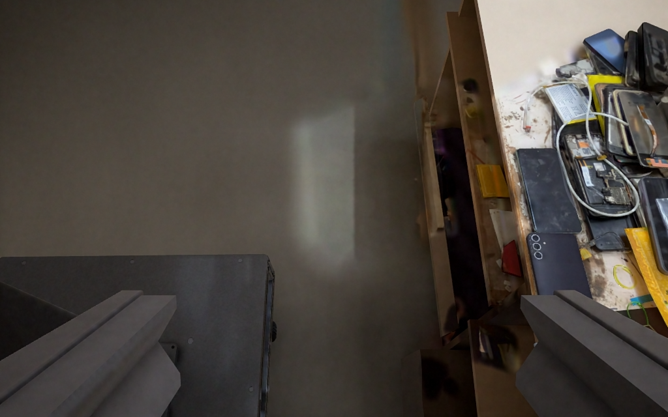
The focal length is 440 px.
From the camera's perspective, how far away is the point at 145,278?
38.00 inches

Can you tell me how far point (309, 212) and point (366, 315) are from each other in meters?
0.395

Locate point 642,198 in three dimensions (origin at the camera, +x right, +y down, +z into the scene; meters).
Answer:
(0.467, -0.015, 0.665)

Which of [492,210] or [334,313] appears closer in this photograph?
[492,210]

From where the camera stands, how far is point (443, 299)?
1205 mm

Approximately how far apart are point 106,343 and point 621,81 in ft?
3.055

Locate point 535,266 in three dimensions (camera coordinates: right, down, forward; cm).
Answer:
(29.2, 8.5, 63.7)

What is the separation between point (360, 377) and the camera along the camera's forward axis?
4.122ft

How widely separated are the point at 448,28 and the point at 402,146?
21.50 inches

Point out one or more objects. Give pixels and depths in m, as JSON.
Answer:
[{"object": "open phone", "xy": [596, 187], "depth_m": 0.687}, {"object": "white charging cable", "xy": [600, 158], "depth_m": 0.700}, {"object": "black phone display panel", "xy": [532, 163], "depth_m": 0.719}]

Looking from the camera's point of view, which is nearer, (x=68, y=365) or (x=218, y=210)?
(x=68, y=365)

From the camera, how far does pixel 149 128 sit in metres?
1.663

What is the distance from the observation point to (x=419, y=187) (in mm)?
1537

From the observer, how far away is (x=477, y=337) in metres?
0.886

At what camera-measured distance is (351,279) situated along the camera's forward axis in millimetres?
1387

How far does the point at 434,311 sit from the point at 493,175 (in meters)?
0.575

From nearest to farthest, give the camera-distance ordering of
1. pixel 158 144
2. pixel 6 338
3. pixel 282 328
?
pixel 6 338, pixel 282 328, pixel 158 144

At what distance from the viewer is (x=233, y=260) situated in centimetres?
98.3
